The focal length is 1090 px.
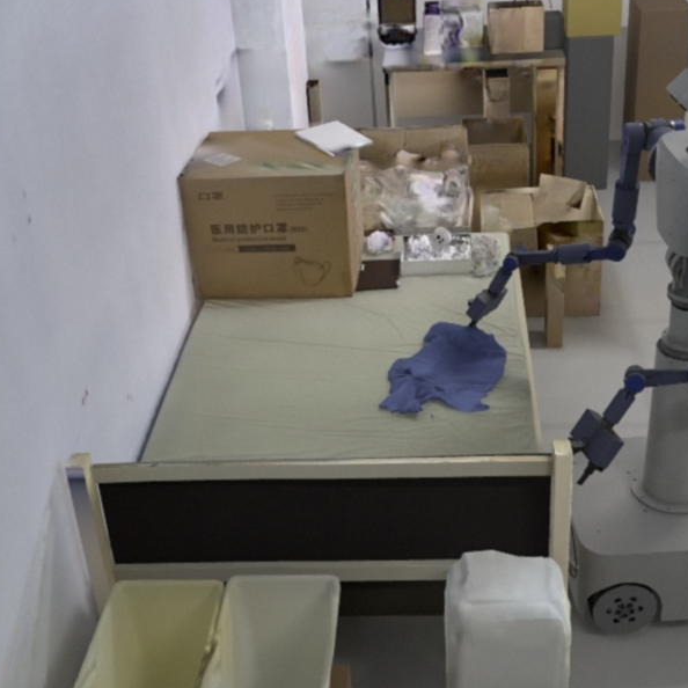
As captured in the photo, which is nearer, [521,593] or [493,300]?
[521,593]

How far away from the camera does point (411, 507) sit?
2745 millimetres

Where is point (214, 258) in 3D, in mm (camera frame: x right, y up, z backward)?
(-486, 320, -4118)

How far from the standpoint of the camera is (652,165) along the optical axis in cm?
297.1

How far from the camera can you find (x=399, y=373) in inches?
142.32

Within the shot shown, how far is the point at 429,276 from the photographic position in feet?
13.956

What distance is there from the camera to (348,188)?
400.7cm

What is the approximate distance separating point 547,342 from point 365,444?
5.257 ft

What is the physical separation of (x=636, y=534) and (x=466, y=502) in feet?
2.258

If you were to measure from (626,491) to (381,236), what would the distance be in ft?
5.407

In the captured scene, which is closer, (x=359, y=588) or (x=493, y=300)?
(x=359, y=588)

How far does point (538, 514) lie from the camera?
273.7cm

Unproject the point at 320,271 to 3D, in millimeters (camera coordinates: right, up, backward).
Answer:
(-89, 272, -4110)

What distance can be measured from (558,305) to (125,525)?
7.733 ft

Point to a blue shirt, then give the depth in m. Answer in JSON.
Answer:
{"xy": [441, 370], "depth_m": 3.609}

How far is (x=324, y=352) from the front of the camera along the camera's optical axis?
3791 mm

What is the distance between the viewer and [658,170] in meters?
2.860

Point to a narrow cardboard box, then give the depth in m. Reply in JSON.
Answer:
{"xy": [557, 313], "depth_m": 4.584}

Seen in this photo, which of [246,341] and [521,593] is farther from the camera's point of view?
[246,341]

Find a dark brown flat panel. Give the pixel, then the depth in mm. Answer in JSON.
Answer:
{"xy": [366, 282], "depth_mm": 4225}

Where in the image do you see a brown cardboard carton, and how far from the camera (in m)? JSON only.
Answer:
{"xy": [264, 206], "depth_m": 4.001}

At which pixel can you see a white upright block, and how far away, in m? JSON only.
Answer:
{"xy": [522, 630], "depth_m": 2.555}

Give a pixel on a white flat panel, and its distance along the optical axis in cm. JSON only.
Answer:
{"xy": [332, 139], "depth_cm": 420.8}
